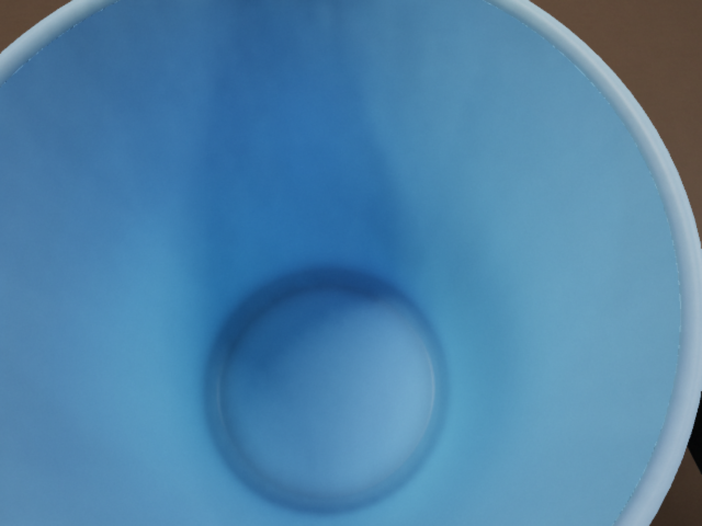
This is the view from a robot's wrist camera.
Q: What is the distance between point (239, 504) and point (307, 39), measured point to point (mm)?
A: 78 mm
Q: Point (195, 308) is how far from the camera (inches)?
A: 4.6 in
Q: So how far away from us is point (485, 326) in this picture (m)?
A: 0.103 m
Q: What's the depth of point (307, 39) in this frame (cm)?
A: 7.9 cm
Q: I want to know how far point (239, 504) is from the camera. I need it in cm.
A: 10.4 cm
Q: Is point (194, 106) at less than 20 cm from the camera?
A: yes
